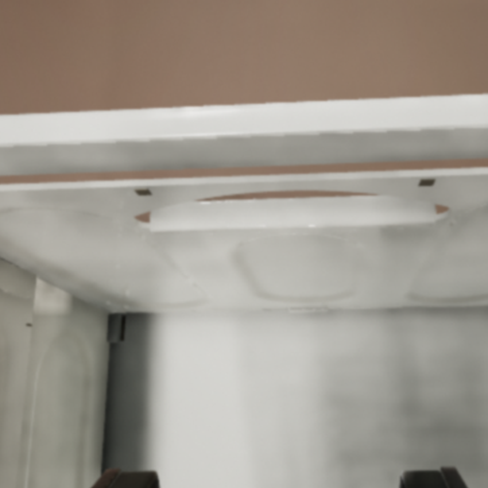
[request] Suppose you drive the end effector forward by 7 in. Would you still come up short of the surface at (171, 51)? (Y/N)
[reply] Y
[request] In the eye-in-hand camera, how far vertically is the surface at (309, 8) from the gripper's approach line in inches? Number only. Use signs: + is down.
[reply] -9.5
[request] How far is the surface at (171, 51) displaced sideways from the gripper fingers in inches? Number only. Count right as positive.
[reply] -4.0
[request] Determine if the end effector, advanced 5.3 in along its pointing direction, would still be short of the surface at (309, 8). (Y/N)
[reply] Y
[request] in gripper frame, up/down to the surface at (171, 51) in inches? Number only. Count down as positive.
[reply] -8.3
